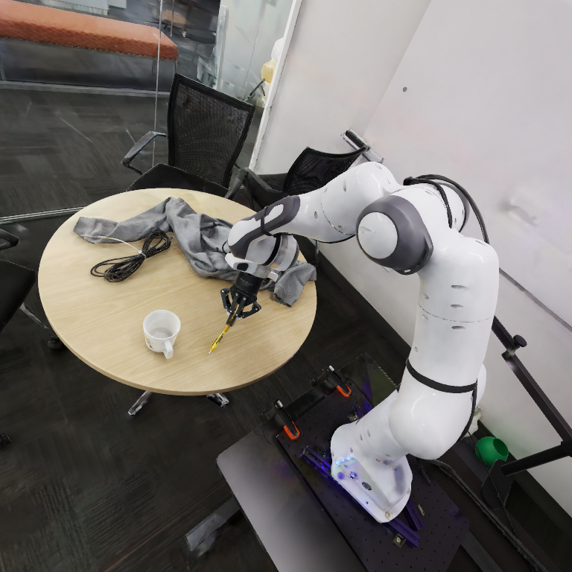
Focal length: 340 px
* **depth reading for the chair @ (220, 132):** 1.89 m
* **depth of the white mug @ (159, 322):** 0.95 m
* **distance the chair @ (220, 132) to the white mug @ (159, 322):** 1.34 m
